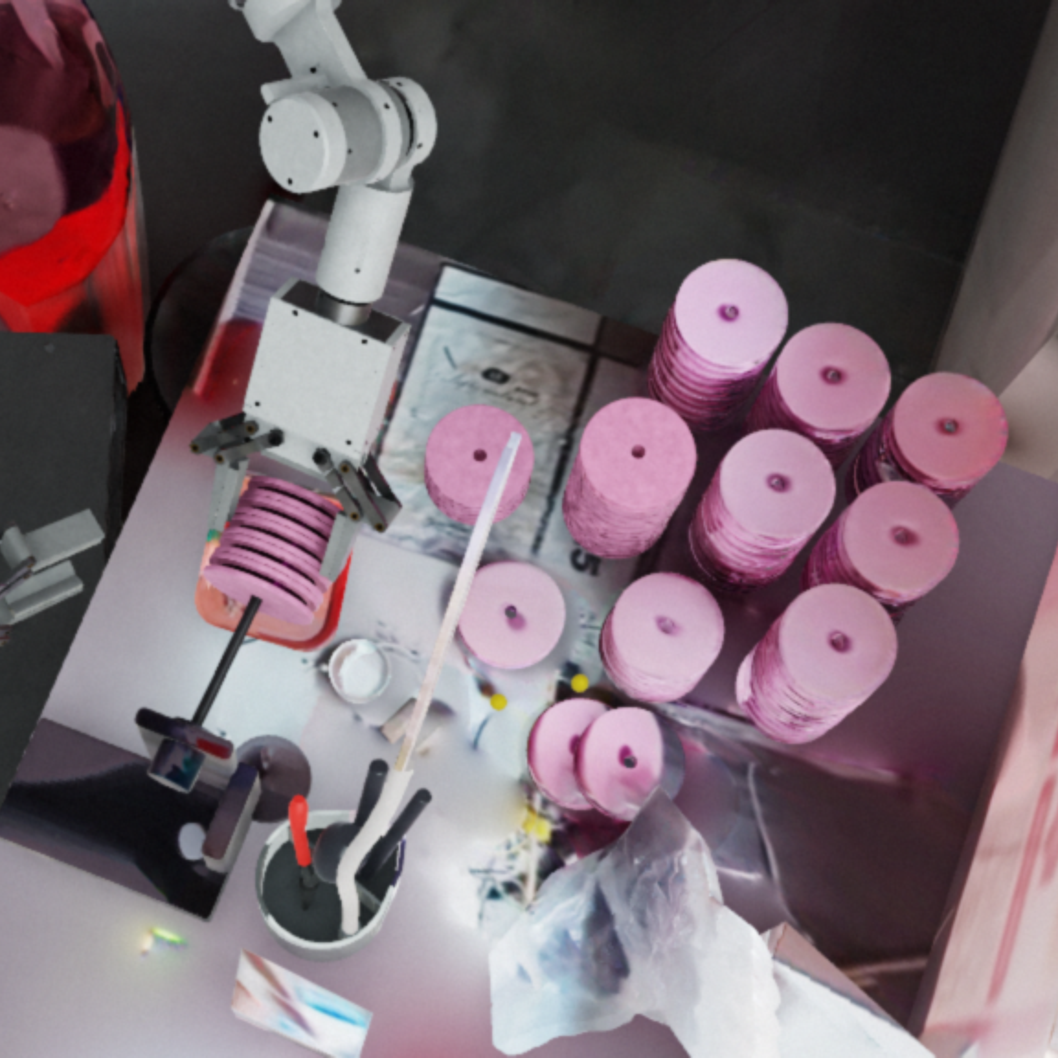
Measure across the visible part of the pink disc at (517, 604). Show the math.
Physical size ≈ 9.0 cm
Edges: (496, 666), (531, 564)
Size in pixels = √((531 − 496)² + (666 − 564)²) = 108 px
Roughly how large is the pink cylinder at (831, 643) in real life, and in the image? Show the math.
Physical size ≈ 8.9 cm
Edges: (775, 643), (896, 643)
Size in pixels = 896 − 775 = 121 px
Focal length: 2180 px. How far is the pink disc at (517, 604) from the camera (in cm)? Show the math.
Depth = focal length × physical size / size in pixels = 2180 × 9.0 / 108 = 181.7 cm
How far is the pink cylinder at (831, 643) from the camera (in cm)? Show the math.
Depth = focal length × physical size / size in pixels = 2180 × 8.9 / 121 = 160.3 cm
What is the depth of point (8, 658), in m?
1.93
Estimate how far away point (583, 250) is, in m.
2.52
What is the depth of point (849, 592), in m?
1.62
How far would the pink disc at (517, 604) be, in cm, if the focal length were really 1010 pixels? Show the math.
Depth = focal length × physical size / size in pixels = 1010 × 9.0 / 108 = 84.2 cm
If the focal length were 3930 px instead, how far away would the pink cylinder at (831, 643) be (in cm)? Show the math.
Depth = focal length × physical size / size in pixels = 3930 × 8.9 / 121 = 289.1 cm
